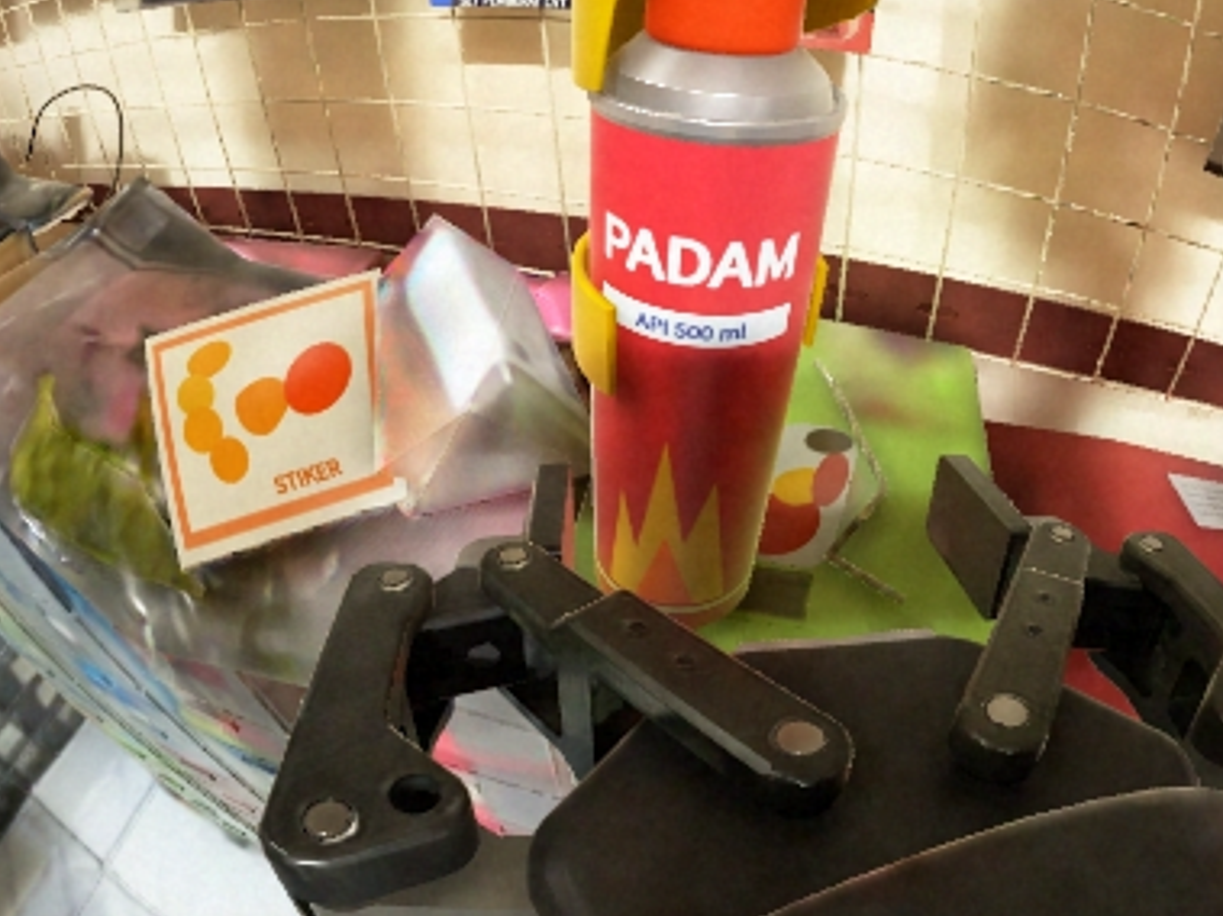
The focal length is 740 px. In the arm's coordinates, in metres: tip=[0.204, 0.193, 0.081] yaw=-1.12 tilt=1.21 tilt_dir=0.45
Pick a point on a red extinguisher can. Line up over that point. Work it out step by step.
Red extinguisher can: pixel (688, 517)
Spot straight below the gripper: (718, 659)
Error right in the picture ≈ -0.012 m
Error up in the picture ≈ 0.010 m
Picture right, in the arm's axes = (cos(yaw), sin(yaw)) = (cos(-1.12), sin(-1.12)) = (0.436, -0.900)
Picture up, in the arm's axes = (-sin(yaw), cos(yaw)) = (0.900, 0.436)
Move = error right * picture right + error up * picture up = -0.012 * (0.436, -0.900) + 0.010 * (0.900, 0.436) = (0.004, 0.015) m
New position = tip + move = (0.204, 0.193) + (0.004, 0.015) = (0.208, 0.208) m
Distance to move = sqrt(0.004^2 + 0.015^2) = 0.016 m
Lined up already (within 0.02 m)? 0.016 < 0.02, so yes
